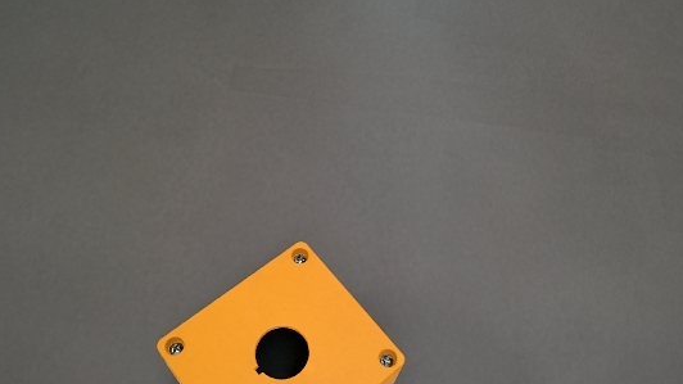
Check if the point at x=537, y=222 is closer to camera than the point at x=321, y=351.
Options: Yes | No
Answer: No
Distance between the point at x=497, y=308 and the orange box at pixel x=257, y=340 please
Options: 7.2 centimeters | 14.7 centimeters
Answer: 14.7 centimeters
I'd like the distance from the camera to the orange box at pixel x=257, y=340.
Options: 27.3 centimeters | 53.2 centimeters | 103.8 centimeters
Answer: 27.3 centimeters
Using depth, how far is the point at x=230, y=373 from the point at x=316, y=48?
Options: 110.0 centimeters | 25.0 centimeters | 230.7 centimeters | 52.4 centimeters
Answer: 25.0 centimeters
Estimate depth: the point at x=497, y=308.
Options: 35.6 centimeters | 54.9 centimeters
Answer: 35.6 centimeters
